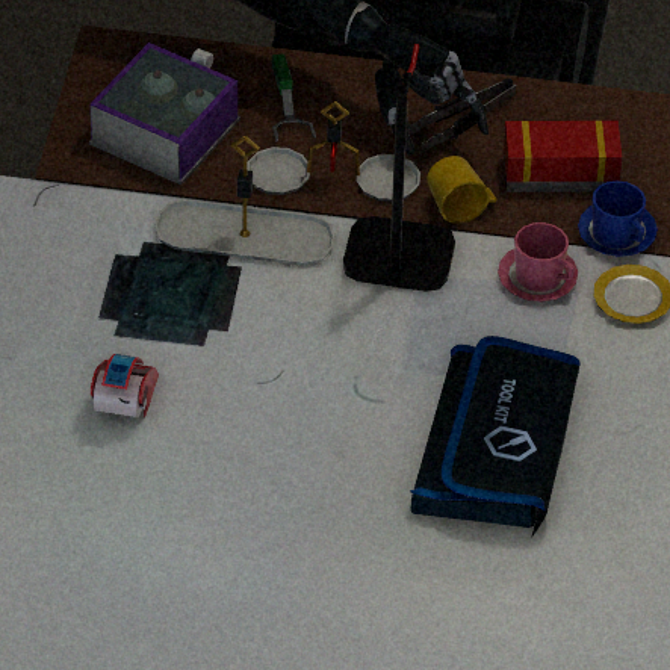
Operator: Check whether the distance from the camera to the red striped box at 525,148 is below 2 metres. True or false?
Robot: False.
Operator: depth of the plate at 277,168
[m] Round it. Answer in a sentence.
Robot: The camera is separated from the plate at 277,168 by 4.4 metres.
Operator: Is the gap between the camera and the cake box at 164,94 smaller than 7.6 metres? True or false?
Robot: True.
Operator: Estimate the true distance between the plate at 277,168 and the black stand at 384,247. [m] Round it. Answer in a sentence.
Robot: Between the plate at 277,168 and the black stand at 384,247, the distance is 0.2 metres.
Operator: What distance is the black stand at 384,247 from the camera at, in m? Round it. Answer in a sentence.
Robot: The black stand at 384,247 appears at a camera distance of 4.3 metres.
